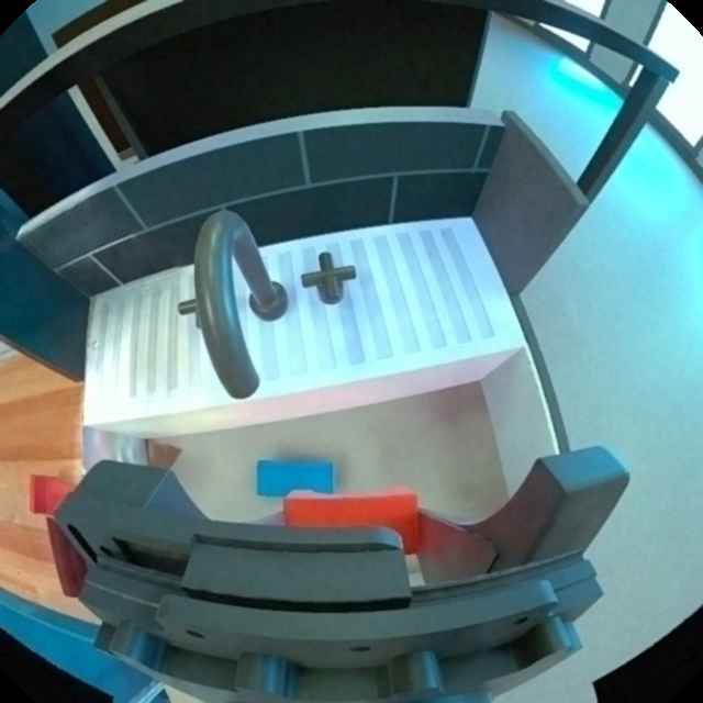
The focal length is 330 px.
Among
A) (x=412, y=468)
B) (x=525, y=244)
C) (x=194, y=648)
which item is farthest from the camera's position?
(x=412, y=468)

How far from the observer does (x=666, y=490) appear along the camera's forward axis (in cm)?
60.8

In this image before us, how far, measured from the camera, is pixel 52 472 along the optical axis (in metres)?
0.174

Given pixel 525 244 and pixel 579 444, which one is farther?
pixel 579 444

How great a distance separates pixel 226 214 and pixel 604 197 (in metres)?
1.581

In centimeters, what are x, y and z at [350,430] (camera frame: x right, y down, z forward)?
(0.0, 6.9, 27.9)

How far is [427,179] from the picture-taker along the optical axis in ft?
0.654

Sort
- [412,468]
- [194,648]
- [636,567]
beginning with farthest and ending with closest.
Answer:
1. [636,567]
2. [412,468]
3. [194,648]

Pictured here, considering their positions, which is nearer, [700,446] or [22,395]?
[22,395]

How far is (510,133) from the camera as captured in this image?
0.158 metres

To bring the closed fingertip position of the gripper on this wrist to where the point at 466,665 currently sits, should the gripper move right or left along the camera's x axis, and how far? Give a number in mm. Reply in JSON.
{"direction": "right", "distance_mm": 18}

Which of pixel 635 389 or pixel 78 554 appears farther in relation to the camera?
pixel 635 389

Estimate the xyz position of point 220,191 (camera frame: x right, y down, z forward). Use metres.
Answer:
(-0.082, -0.100, 0.175)

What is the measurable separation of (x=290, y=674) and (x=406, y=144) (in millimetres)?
225

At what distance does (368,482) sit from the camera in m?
0.263

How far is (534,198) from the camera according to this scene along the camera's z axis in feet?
0.524

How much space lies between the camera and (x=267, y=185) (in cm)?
18.0

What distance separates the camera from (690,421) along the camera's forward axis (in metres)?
0.674

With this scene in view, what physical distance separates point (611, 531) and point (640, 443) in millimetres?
275

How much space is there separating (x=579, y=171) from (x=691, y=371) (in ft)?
3.176

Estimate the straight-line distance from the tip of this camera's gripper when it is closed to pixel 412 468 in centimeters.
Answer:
13.1

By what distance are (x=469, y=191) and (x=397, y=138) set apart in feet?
0.265

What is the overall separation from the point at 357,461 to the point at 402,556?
243 millimetres

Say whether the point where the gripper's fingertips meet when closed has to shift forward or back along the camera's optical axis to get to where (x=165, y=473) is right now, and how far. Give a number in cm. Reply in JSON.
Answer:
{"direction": "back", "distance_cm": 10.0}

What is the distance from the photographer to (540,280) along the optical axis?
84.6 centimetres

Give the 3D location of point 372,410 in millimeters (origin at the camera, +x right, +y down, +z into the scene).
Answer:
(19, 52, 285)

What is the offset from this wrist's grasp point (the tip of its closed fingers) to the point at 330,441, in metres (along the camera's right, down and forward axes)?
(-0.017, -0.004, 0.127)
